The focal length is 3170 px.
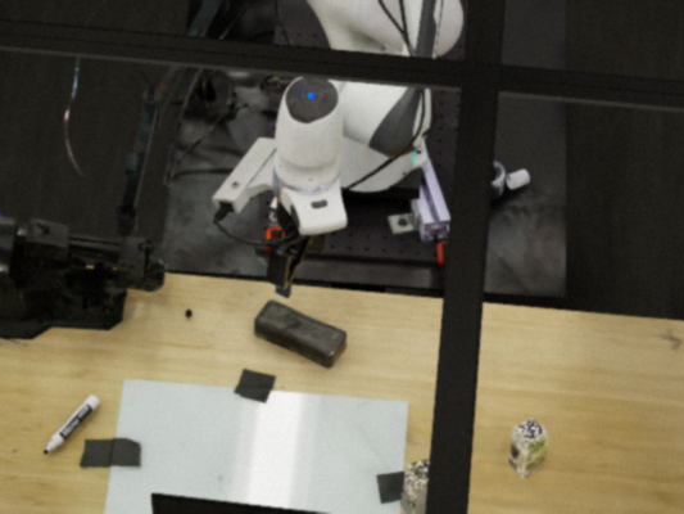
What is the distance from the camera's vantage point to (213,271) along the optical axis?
460.8cm

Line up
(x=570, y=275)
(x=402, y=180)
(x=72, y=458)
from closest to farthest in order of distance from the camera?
1. (x=72, y=458)
2. (x=402, y=180)
3. (x=570, y=275)

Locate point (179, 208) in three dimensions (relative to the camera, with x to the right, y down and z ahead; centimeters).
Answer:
(-24.1, -7.1, 468.3)

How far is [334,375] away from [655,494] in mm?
478

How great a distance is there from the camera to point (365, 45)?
4470 mm

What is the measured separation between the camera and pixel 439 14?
13.633 ft

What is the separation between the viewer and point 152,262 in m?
4.401

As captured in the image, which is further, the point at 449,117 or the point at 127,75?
the point at 127,75

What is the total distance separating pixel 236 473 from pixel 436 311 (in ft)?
1.344

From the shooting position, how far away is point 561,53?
194.14 inches

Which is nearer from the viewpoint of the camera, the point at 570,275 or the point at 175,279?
the point at 175,279

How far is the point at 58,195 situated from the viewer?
18.506 ft

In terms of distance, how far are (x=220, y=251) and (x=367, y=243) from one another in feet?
0.710

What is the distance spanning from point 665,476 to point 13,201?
1694 mm

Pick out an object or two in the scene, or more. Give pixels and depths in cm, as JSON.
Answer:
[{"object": "dark grey eraser", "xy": [303, 341], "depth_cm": 443.4}, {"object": "black tape", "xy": [108, 455], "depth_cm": 432.2}, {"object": "marker", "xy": [64, 431], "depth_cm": 432.7}, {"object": "small mottled block", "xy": [533, 434], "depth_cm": 427.6}]

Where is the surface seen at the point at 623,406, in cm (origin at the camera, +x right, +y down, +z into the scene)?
(39.2, 20.9, 441.8)

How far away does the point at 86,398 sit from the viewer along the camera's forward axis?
14.332 ft

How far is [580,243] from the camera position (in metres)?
5.619
